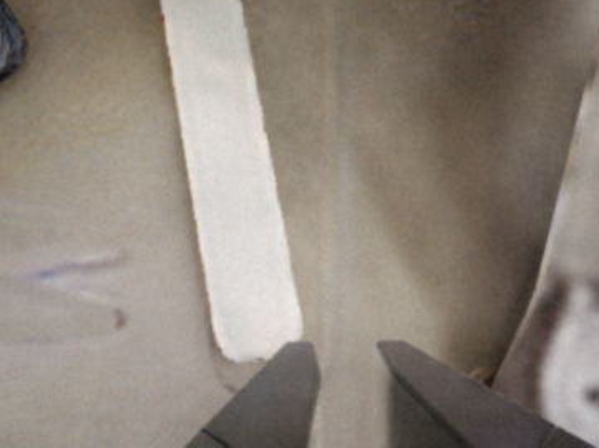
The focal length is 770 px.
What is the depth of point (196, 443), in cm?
7.1
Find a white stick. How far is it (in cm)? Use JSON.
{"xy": [236, 239], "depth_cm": 15.9}
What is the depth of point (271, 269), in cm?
15.8
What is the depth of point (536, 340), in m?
0.129
